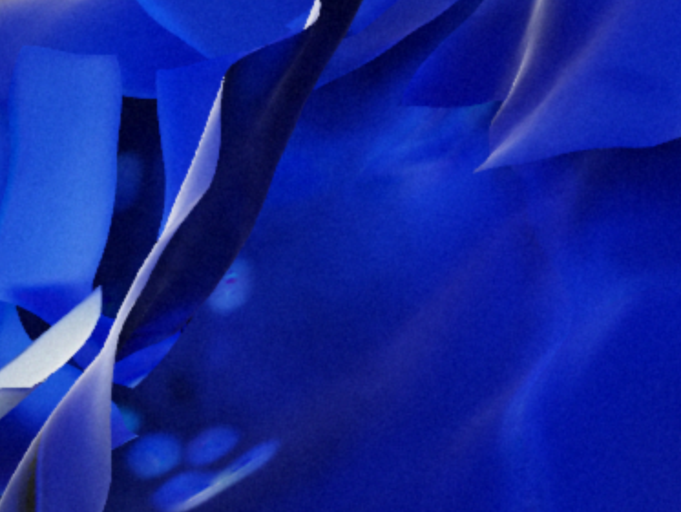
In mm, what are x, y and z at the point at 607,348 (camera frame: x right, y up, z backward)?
(42, -15, -293)

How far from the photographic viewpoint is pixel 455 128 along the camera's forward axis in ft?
1.207

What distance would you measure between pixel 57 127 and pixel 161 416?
7.0cm

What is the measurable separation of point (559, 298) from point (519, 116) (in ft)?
0.109

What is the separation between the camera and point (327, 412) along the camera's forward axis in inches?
13.12

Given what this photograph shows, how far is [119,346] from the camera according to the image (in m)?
0.292

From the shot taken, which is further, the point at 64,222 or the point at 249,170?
the point at 64,222

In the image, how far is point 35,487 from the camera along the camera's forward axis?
0.268 meters

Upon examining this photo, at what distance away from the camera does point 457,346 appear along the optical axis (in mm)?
321

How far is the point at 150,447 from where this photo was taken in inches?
13.89

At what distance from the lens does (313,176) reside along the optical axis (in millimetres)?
387

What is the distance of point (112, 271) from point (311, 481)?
0.095 meters

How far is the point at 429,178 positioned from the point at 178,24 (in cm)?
7.7

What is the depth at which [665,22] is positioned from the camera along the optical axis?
0.307 meters

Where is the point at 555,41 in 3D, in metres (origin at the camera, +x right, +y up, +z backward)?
(0.038, 0.038, -0.326)

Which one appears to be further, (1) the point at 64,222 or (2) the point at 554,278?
(1) the point at 64,222

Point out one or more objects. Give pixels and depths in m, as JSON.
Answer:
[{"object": "crumpled blue sheet", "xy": [201, 103], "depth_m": 0.380}]
